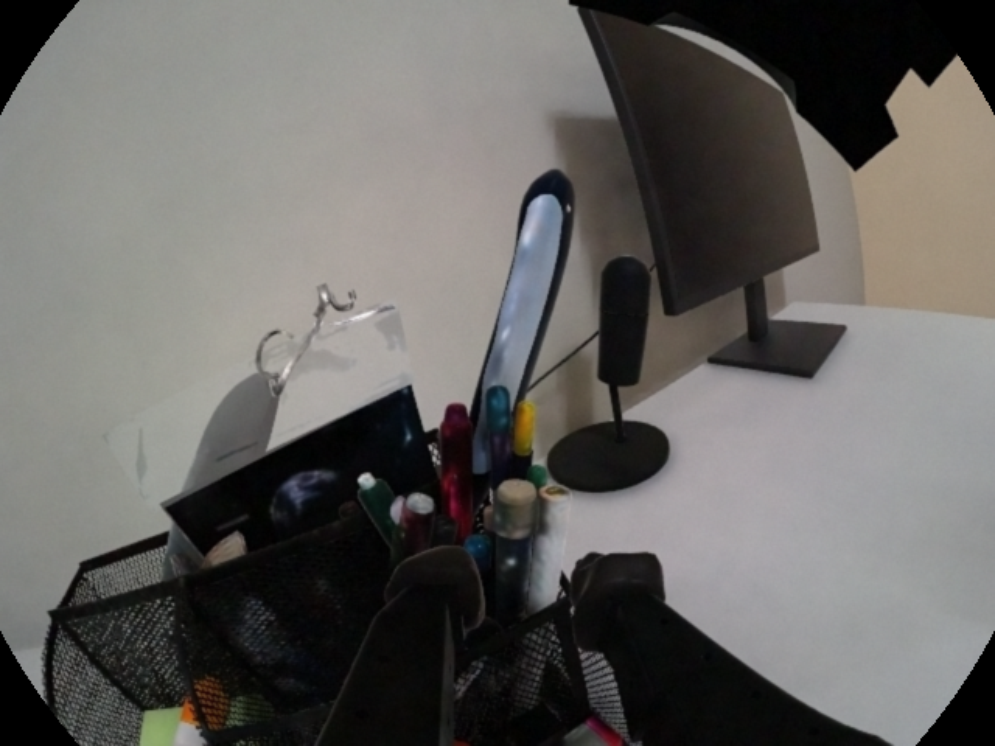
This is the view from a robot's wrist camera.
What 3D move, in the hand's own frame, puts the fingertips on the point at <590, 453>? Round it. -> right 8 cm, down 8 cm, forward 26 cm
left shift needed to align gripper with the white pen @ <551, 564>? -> no
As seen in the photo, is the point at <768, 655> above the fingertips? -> no
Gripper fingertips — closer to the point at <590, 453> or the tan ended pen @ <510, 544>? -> the tan ended pen @ <510, 544>
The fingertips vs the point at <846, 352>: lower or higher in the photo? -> lower
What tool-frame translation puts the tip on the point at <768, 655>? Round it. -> right 13 cm, down 10 cm, forward 2 cm
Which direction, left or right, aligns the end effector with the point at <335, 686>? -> left
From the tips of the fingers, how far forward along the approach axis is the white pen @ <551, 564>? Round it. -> roughly 2 cm
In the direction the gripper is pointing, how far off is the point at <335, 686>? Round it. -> roughly 3 cm
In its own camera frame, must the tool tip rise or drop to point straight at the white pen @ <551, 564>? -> down
